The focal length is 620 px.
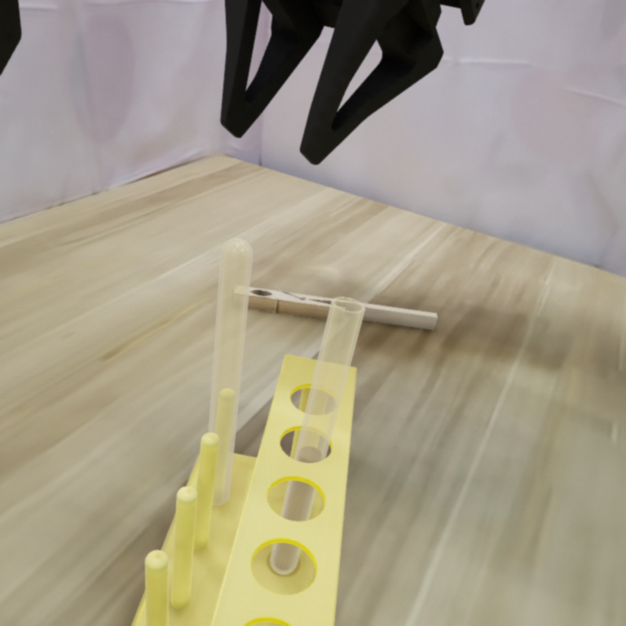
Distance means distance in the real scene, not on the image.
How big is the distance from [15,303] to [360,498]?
312 mm

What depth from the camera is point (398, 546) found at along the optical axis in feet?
1.114

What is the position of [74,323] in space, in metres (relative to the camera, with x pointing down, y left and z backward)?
(0.008, 0.183, -0.479)

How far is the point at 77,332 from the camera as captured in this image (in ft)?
1.536

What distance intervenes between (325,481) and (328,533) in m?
0.026

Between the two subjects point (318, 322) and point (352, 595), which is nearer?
point (352, 595)

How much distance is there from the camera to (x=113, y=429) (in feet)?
1.261

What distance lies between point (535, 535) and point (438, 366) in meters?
0.169

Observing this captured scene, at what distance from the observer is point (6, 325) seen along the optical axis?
46.3cm

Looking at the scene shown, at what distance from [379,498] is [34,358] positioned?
0.254m

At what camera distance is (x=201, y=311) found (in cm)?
52.2

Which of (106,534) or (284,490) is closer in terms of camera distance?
(106,534)

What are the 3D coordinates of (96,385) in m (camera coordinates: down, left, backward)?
(0.048, 0.145, -0.419)

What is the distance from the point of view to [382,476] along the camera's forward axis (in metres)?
0.385

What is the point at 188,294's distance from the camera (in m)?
0.543

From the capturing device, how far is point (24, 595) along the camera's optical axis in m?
0.283

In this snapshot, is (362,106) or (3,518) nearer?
(362,106)

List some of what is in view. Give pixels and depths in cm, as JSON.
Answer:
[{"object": "translucent test tube", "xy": [234, 303], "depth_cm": 27.1}, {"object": "clear test tube", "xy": [326, 380], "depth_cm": 25.3}, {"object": "wooden test tube holder", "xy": [314, 304], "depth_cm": 53.4}]
